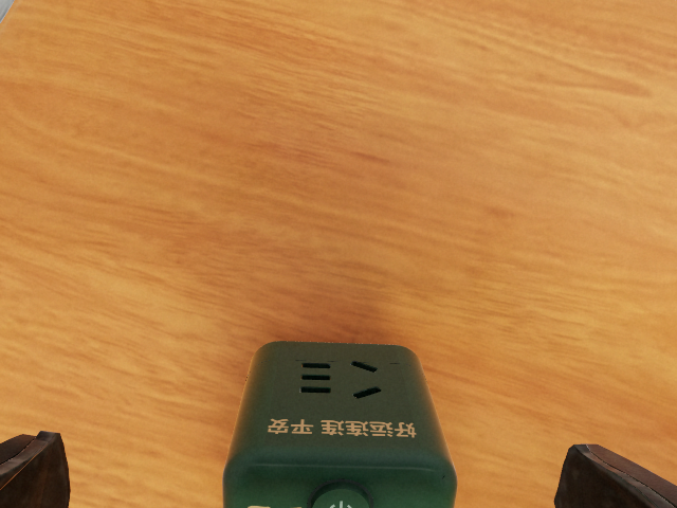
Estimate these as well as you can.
> In the left-right direction, how far is the spot at (424, 133) from the fingers? Measure in meters.
right: 0.047
> How much do the fingers need to go left or right to get in line with the spot at (179, 186)? Measure in meters.
left: 0.062
> The spot at (482, 70) — how much sideways and how much up or down to line up? Measure in meters.
right: 0.079 / up: 0.054
> After a 0.1m push forward along its pointing axis, is the end effector still shy of the spot at (179, 186)? (yes/no)
yes
> In gripper-forward terms, how far away is the spot at (482, 70) from the tips? Measure in meters. Digits only.
0.207
